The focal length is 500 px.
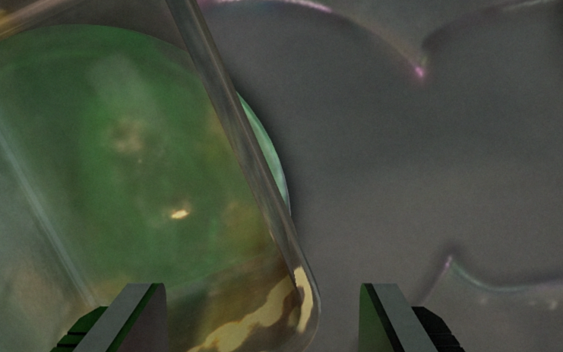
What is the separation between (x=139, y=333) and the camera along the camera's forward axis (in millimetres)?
87

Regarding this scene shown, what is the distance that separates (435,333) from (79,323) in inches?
2.56

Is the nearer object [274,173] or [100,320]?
[100,320]

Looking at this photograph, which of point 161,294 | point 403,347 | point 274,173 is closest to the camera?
point 403,347

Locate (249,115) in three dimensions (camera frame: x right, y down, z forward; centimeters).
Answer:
(-1.5, -2.8, 23.2)

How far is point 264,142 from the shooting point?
234 millimetres

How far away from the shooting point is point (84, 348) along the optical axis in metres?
0.08

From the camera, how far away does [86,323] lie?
93 mm

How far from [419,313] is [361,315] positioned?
0.50 inches

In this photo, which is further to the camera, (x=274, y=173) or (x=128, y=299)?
(x=274, y=173)

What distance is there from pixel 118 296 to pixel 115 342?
0.057ft

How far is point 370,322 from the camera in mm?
94

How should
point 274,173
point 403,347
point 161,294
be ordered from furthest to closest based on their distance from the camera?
point 274,173 → point 161,294 → point 403,347

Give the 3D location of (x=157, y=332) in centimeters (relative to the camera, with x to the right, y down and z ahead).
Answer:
(-2.5, 3.1, 9.9)

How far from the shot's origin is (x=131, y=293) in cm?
9.6

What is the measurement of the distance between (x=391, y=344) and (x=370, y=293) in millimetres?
18

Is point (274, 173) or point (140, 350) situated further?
point (274, 173)

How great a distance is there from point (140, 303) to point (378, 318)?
4.3 cm

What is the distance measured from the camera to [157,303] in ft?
0.33

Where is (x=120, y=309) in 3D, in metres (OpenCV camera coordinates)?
(-0.029, 0.024, 0.089)

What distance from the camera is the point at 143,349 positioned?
9.0 centimetres

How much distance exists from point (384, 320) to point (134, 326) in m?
0.04

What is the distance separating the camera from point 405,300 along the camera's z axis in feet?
0.30
